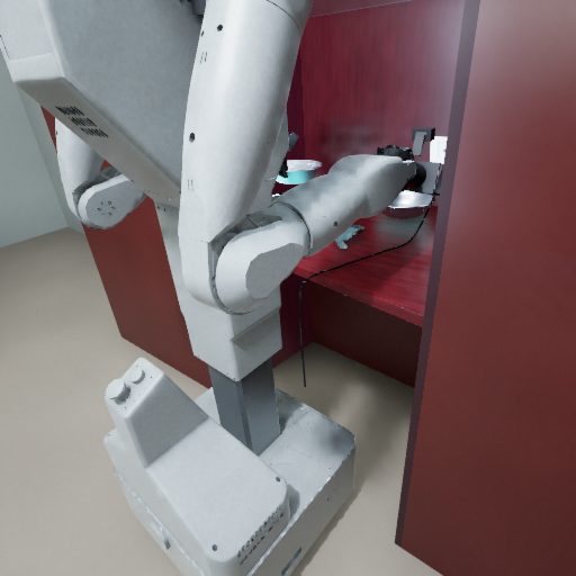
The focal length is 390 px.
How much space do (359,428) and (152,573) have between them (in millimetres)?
774

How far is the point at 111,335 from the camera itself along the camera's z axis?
2.032 metres

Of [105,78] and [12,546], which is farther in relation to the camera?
[12,546]

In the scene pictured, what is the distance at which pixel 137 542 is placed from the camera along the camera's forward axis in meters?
1.121

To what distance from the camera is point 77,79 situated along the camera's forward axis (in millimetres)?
453

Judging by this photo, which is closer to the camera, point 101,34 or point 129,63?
point 101,34

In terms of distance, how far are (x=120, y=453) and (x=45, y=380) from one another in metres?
1.136

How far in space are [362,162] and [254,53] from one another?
1.005 feet

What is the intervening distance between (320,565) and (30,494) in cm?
96.4

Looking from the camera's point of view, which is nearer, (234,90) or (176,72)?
(234,90)

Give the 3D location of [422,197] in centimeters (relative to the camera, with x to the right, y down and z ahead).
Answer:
(40.5, -27.3, 116.7)

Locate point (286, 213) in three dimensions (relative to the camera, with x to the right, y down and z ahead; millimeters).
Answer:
(-2, -103, 535)

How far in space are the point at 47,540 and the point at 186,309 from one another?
2.913 feet

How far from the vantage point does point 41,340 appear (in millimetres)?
2040

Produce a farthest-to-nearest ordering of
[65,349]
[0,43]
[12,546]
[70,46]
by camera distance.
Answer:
[65,349] > [12,546] > [0,43] > [70,46]

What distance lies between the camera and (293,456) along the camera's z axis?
1.042 m

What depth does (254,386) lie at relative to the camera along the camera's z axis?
0.946m

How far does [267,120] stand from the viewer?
16.95 inches

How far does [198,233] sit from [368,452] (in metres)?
1.144

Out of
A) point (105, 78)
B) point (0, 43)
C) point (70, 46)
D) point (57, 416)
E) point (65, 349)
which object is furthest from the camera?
point (65, 349)

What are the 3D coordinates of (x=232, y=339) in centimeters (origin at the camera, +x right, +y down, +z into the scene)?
(-11.4, 10.5, 79.5)

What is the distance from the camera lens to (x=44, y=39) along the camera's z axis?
0.443 m

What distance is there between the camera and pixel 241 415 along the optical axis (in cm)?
95.5
